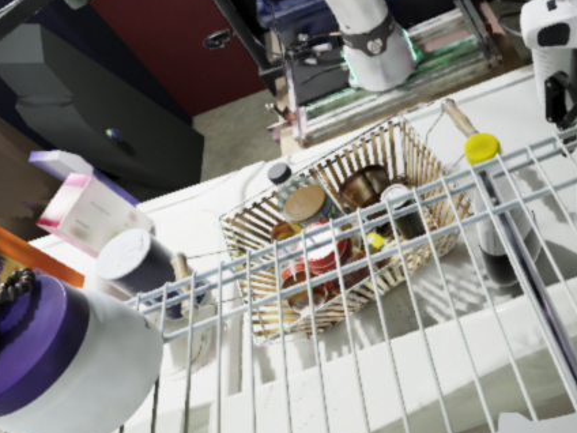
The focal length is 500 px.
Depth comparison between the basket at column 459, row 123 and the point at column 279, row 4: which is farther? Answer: point at column 279, row 4
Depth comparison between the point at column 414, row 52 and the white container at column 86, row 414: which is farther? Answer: point at column 414, row 52
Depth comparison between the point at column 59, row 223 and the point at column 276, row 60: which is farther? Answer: point at column 276, row 60
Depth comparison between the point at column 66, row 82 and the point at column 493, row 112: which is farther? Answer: point at column 66, row 82
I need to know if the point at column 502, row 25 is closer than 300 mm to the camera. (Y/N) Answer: N.
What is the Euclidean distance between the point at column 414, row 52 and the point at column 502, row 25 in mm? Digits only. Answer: 606
